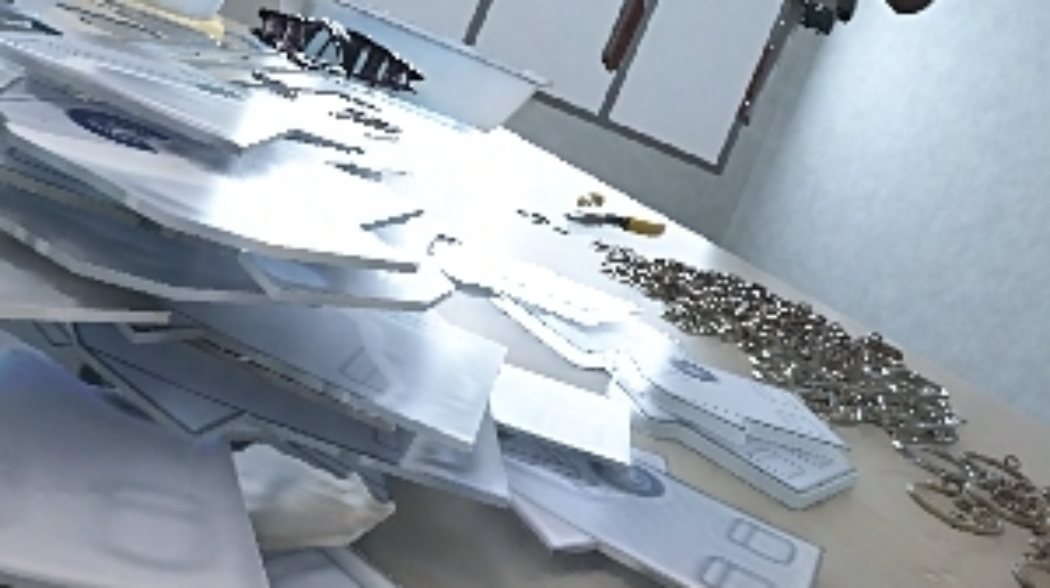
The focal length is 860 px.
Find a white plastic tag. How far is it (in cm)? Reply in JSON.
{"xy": [715, 404], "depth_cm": 17.4}
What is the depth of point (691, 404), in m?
0.167
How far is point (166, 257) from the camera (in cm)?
6.5
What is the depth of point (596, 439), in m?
0.124
